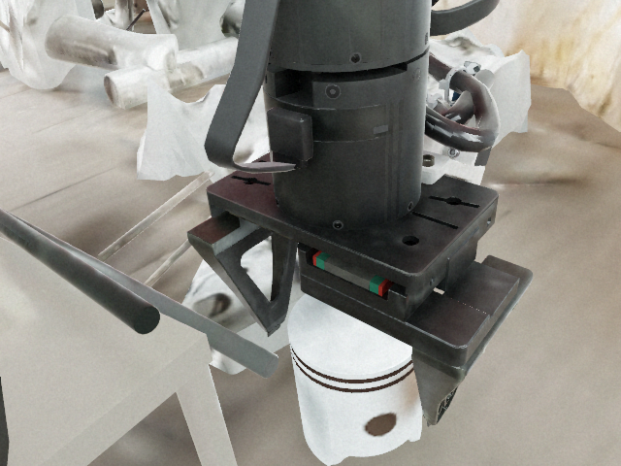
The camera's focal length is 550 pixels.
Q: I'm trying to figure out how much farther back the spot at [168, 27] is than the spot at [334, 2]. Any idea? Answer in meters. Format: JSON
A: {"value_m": 0.608}
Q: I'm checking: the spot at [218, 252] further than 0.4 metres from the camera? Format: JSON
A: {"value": false}
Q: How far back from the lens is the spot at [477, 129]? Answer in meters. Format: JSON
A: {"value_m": 0.209}
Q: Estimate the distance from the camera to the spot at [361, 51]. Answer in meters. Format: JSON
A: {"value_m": 0.159}
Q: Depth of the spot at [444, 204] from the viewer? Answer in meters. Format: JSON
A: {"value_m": 0.204}
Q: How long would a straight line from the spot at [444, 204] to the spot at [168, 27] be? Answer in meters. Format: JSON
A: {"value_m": 0.666}
